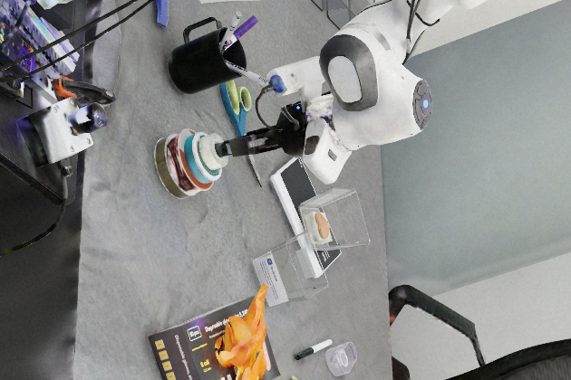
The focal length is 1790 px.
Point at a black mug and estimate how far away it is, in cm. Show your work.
Location: (205, 67)
Opposite edges: (167, 68), (240, 41)
Apparent size = √((240 - 167)² + (68 - 41)²) = 78 px
True size ≈ 12.4 cm
Distance = focal length · true size / apparent size = 1790 · 12.4 / 78 = 284.6 cm
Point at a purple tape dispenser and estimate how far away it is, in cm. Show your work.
Location: (345, 362)
Opposite edges: (338, 345), (346, 373)
Apparent size = √((346 - 338)² + (373 - 345)²) = 29 px
True size ≈ 4.9 cm
Distance = focal length · true size / apparent size = 1790 · 4.9 / 29 = 302.4 cm
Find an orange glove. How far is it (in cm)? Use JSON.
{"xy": [249, 337], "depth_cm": 258.6}
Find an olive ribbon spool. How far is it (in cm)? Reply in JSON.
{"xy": [162, 175], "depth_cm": 269.9}
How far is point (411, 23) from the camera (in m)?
2.52
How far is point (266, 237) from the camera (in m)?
2.96
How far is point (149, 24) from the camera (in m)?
2.82
